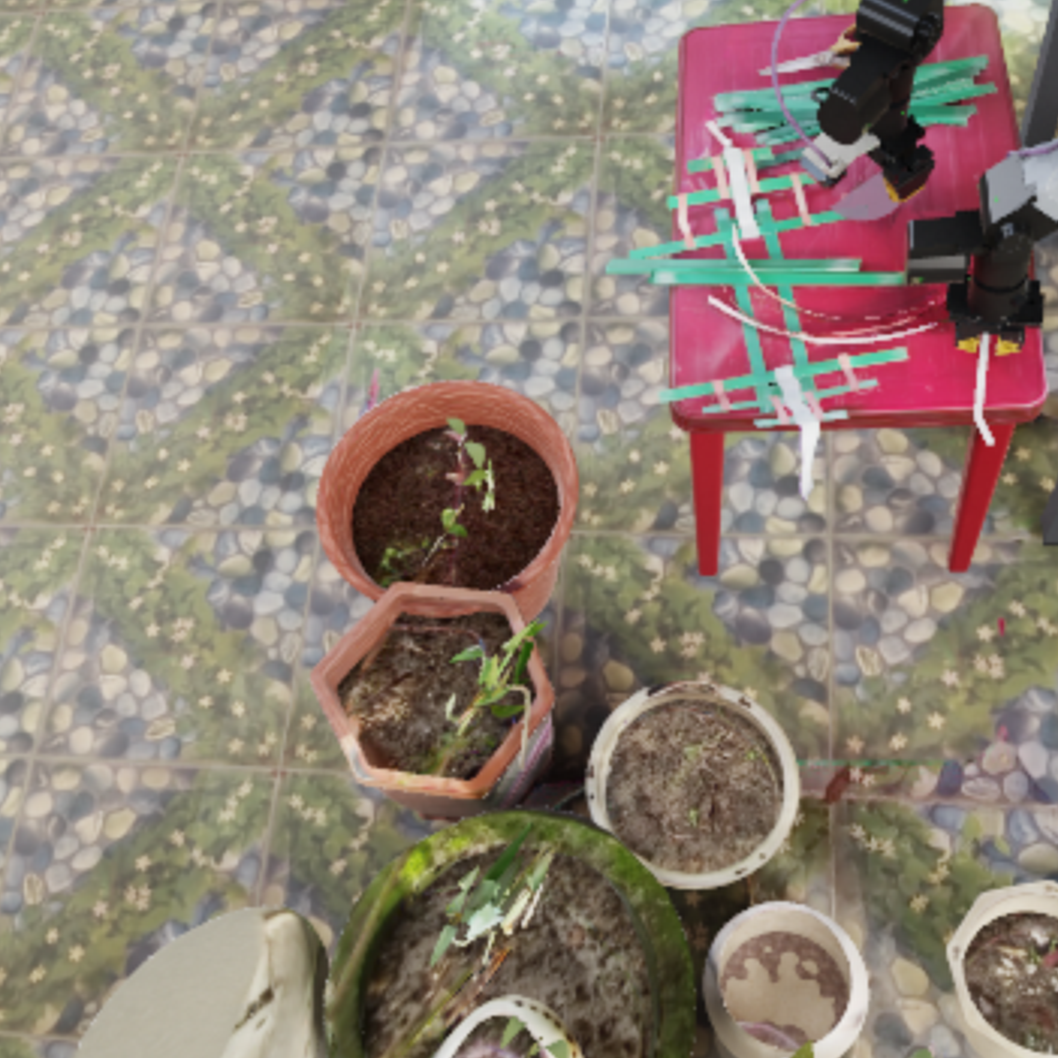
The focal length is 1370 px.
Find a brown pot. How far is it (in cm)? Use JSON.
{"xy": [435, 736], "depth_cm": 175.8}
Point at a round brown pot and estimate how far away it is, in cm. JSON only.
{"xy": [498, 456], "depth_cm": 199.0}
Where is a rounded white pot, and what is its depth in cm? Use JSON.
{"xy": [752, 978], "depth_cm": 180.2}
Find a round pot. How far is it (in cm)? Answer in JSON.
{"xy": [724, 809], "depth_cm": 176.9}
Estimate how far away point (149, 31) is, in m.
2.798
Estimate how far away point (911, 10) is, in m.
1.427
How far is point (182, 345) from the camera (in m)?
2.427
